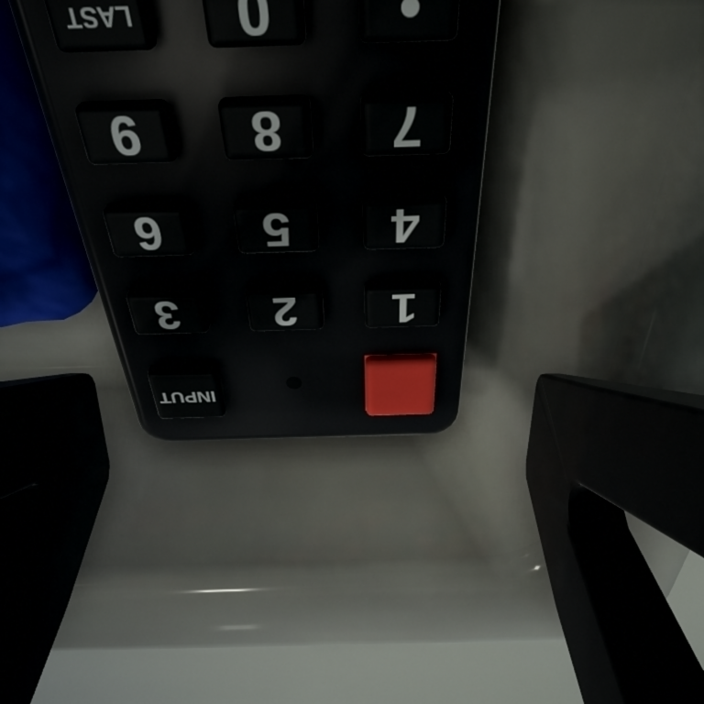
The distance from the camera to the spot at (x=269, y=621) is 9.6 cm.
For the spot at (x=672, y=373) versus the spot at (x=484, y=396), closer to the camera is the spot at (x=672, y=373).
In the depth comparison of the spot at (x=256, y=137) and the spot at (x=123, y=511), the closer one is the spot at (x=256, y=137).
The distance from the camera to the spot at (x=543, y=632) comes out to 9.8 cm.
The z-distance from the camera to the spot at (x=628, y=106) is 6.1 cm.
